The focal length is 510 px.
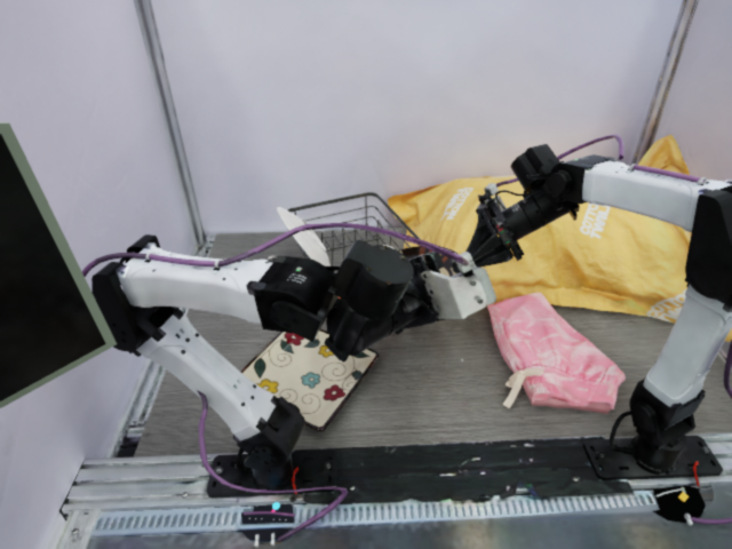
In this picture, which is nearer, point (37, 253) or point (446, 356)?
point (37, 253)

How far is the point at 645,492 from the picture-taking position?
0.790 meters

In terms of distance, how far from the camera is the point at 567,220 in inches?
44.93

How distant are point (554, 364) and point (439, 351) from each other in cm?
22.0

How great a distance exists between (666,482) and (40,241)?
35.28 inches

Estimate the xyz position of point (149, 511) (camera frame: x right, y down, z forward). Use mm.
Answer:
(-329, 360, 777)

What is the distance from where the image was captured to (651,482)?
0.801 m

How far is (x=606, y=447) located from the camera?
84.2cm

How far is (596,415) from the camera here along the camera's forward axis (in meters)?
0.905

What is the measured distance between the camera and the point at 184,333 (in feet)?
2.239

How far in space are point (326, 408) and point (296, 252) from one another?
539 mm

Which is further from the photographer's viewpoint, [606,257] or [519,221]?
[606,257]

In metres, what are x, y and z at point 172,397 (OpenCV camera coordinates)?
(-0.361, 0.229, 0.954)

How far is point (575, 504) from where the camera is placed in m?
0.776

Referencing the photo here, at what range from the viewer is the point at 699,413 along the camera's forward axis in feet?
2.971

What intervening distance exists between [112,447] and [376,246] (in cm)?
68.8

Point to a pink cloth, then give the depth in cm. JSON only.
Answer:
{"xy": [567, 364], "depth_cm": 95.1}

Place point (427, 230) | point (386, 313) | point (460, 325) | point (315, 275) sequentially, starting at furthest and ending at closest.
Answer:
point (427, 230), point (460, 325), point (315, 275), point (386, 313)
